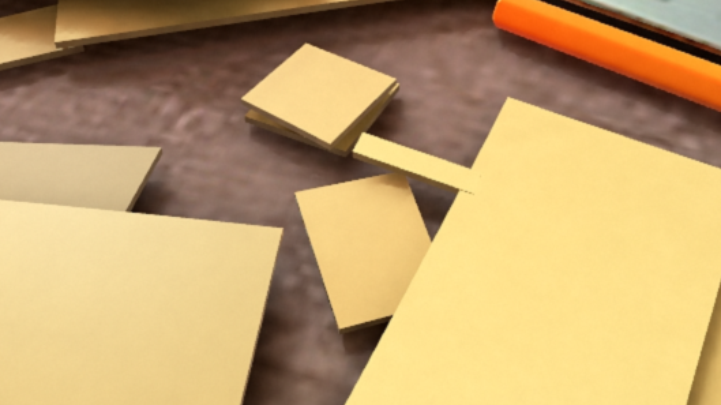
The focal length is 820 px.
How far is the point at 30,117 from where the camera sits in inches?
5.50

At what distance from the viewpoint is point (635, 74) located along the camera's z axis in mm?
142

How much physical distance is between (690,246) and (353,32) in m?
0.071

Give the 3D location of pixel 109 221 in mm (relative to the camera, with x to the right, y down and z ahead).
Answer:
(-36, 3, 116)

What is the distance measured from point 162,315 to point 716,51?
100 millimetres

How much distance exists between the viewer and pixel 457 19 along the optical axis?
15.7 cm

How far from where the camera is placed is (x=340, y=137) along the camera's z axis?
0.130m

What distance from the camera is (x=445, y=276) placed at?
0.113 meters

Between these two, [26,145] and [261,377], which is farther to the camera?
[26,145]

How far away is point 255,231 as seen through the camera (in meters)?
0.116

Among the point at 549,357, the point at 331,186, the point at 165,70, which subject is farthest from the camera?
the point at 165,70

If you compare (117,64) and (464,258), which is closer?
(464,258)

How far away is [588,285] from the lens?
0.112 metres

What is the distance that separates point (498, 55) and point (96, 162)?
0.073 metres

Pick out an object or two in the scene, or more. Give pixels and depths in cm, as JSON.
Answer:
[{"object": "small yellow cardboard rectangle", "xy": [316, 102], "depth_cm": 13.5}, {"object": "orange pencil", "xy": [652, 59], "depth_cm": 14.0}, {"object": "yellow-tan card scrap", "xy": [14, 41], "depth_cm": 14.8}]

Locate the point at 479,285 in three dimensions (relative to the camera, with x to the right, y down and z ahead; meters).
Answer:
(0.016, 0.011, 0.112)

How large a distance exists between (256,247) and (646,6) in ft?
0.271

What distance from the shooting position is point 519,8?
148 millimetres
